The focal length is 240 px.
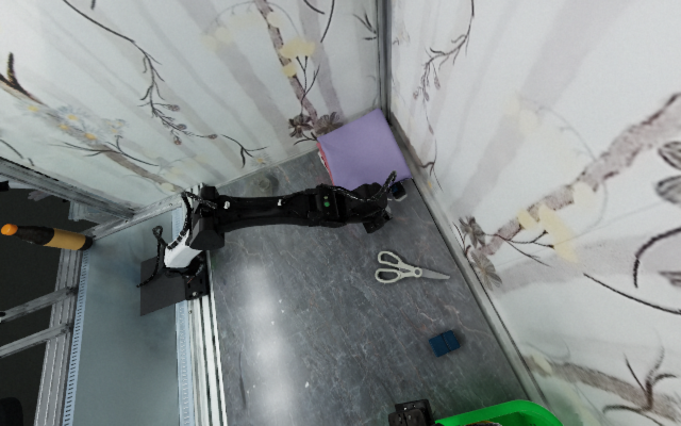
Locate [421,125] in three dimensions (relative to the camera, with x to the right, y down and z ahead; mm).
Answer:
(225, -243, 669)

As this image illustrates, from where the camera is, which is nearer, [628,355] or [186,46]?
[628,355]

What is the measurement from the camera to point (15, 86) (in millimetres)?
503

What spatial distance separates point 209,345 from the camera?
0.70 m

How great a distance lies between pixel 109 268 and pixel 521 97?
1237 millimetres

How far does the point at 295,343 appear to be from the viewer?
660 mm

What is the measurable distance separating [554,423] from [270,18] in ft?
3.22

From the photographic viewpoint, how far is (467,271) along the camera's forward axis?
2.167 ft

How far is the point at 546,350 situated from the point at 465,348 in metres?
0.16

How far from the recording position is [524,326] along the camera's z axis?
1.749 feet

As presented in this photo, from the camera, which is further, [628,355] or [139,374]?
[139,374]

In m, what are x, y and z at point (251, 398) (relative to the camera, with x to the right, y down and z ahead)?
(-0.233, 0.486, 0.633)

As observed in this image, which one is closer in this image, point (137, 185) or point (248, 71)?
point (248, 71)

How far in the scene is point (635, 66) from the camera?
20.9 cm

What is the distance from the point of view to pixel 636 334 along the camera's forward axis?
30.0cm

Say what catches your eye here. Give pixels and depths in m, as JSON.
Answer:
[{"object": "white scissors", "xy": [408, 268], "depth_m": 0.662}, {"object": "dark blue small case", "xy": [446, 341], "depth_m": 0.579}]

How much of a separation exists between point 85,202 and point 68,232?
15.5cm

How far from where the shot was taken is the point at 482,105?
412mm
